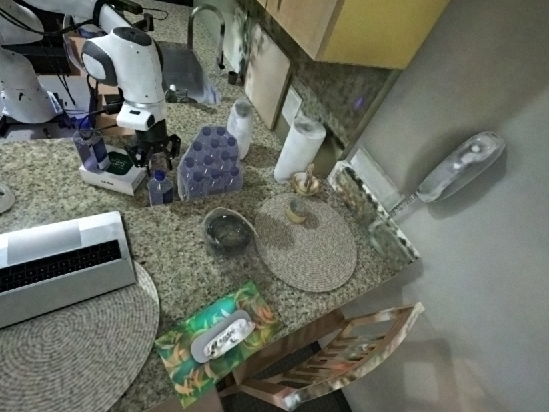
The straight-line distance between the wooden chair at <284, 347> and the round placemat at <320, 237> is 42.1 centimeters.
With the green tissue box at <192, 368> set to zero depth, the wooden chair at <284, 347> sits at 42.9 centimeters.
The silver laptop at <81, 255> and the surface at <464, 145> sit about 95.1 centimeters from each other.
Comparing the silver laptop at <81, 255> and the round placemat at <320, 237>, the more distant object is the round placemat.
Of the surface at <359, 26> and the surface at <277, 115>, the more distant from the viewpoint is the surface at <277, 115>.
